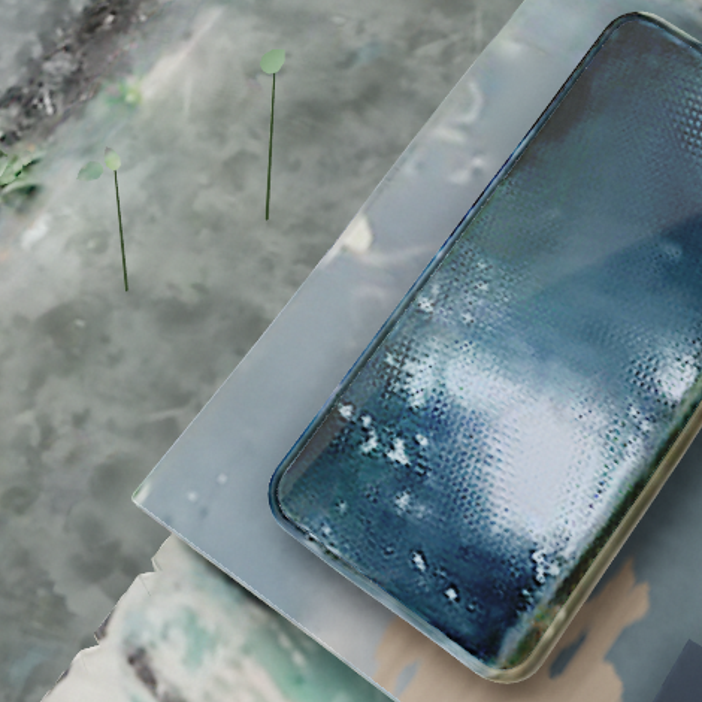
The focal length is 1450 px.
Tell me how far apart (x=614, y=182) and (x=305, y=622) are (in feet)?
0.43

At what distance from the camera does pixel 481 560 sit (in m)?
0.34

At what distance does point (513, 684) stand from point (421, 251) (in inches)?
4.50

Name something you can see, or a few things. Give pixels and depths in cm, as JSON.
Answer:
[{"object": "smartphone", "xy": [626, 165], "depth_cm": 36.0}]

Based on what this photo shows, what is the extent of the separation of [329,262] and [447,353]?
49 millimetres

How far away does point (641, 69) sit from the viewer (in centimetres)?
36.6

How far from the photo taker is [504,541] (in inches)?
13.43

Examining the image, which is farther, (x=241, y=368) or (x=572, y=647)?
(x=241, y=368)

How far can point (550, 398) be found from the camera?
13.71 inches

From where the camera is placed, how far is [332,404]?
0.36 meters

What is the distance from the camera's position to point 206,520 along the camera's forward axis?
0.37 meters

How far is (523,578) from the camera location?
33.8 centimetres

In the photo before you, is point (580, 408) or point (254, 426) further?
point (254, 426)

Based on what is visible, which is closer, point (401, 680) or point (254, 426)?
point (401, 680)

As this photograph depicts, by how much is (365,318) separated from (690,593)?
4.24 inches

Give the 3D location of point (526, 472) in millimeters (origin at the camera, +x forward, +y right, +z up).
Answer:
(344, 42, -29)

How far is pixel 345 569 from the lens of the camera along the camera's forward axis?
1.135 feet

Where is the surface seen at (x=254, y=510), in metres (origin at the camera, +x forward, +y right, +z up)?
(0.367, -0.024, -0.040)
